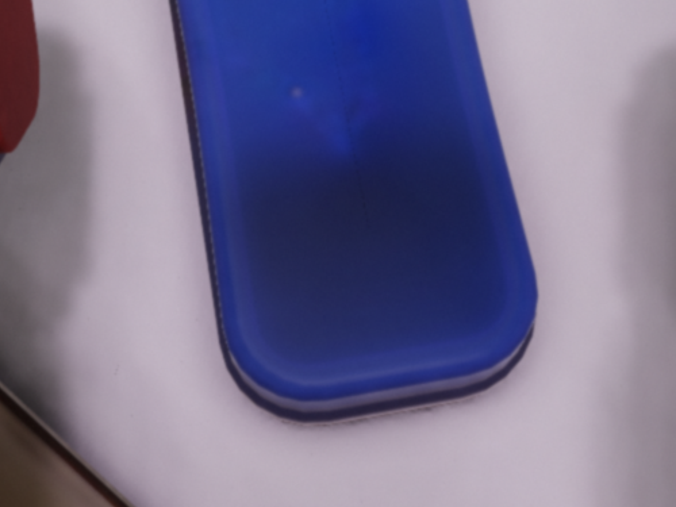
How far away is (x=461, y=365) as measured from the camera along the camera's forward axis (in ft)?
0.581

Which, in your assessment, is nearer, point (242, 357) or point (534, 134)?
point (242, 357)

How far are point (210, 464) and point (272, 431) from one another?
0.012m

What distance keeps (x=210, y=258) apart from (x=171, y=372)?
0.022m

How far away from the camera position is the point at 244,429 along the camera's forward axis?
0.195m

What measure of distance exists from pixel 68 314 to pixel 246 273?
4.0 cm

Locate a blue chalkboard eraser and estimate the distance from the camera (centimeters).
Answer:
(398, 285), 18.1 centimeters

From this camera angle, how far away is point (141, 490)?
191mm

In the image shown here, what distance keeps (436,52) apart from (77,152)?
71 millimetres

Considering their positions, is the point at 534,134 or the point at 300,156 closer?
the point at 300,156

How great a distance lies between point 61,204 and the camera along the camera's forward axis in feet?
0.681

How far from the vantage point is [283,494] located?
191 millimetres

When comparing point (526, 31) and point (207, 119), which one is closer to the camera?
point (207, 119)

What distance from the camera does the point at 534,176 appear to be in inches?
8.25

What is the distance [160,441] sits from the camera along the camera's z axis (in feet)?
0.636

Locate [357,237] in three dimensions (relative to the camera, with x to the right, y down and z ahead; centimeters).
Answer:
(0.3, -0.3, 18.3)

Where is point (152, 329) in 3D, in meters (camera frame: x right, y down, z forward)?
(-0.034, 0.014, 0.200)

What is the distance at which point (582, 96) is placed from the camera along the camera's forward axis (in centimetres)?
21.5
